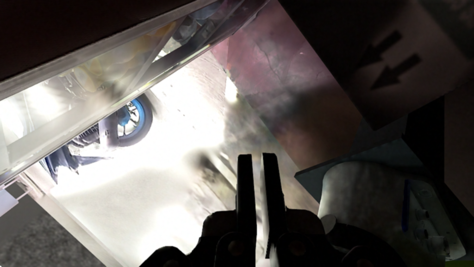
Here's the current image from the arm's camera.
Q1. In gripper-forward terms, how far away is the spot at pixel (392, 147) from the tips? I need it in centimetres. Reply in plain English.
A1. Roughly 17.5 cm ahead of the tips.

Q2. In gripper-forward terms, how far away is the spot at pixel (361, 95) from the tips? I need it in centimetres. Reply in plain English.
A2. Roughly 15.0 cm ahead of the tips.

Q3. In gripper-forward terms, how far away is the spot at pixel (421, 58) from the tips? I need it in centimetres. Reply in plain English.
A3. Roughly 13.0 cm ahead of the tips.

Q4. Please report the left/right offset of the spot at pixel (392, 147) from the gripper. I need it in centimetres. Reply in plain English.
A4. My estimate is 19.9 cm right.

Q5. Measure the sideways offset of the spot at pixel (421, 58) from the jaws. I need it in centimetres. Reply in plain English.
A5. 14.8 cm right to line up with the spot at pixel (421, 58).

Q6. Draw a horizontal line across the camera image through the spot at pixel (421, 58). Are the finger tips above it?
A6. No.

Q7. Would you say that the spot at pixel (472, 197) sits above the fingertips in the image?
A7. No.

